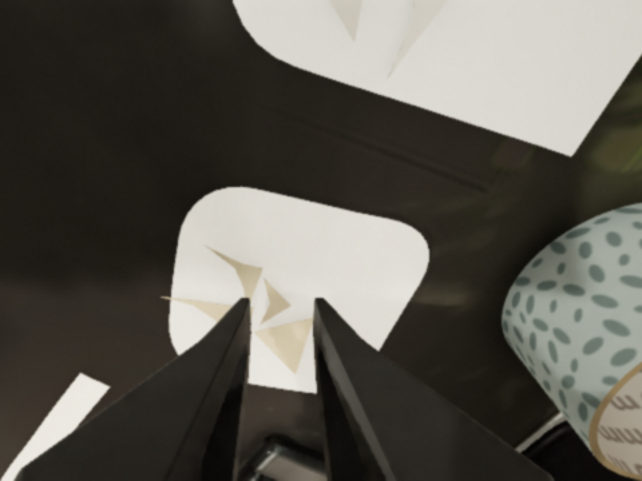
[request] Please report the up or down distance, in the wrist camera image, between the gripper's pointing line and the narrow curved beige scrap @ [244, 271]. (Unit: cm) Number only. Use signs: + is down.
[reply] -1.0
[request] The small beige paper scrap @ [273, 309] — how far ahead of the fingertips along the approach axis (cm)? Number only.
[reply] 1.0
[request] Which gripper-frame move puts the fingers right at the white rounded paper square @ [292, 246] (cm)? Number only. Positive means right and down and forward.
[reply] (0.3, -1.8, 1.2)
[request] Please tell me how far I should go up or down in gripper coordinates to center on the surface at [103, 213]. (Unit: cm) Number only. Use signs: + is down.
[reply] -3.0
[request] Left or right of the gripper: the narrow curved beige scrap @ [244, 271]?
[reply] left
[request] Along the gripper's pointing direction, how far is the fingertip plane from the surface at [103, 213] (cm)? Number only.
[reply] 1.3
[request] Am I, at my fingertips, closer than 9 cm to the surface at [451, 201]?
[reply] yep
